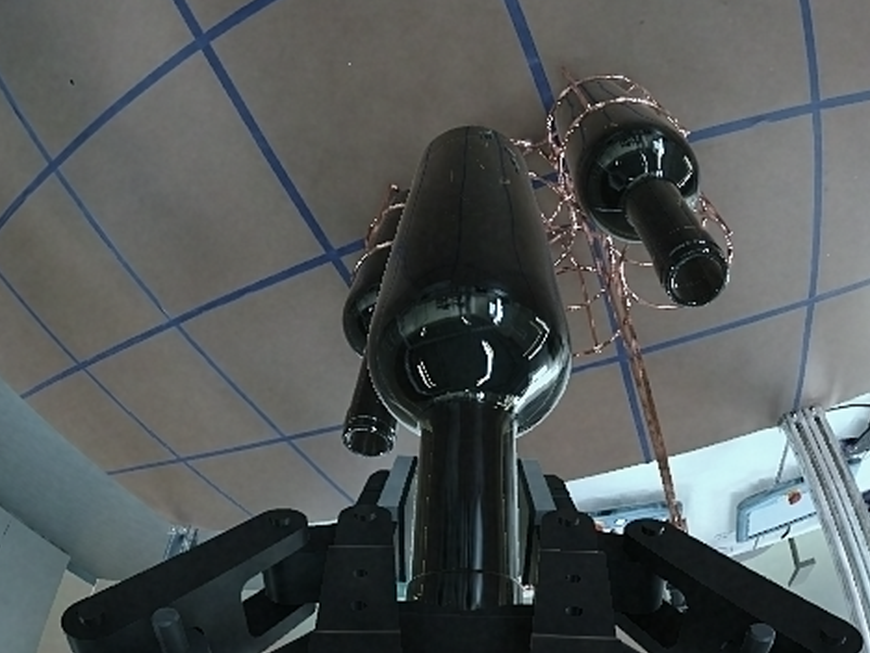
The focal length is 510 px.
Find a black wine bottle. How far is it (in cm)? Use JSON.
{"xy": [436, 360], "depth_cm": 14.6}
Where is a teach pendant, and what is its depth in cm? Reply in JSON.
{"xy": [781, 512], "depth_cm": 94.0}
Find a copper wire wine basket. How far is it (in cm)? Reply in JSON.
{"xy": [572, 204], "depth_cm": 31.4}
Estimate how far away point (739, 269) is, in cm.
47.2
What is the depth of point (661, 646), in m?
0.085
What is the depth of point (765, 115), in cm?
36.1
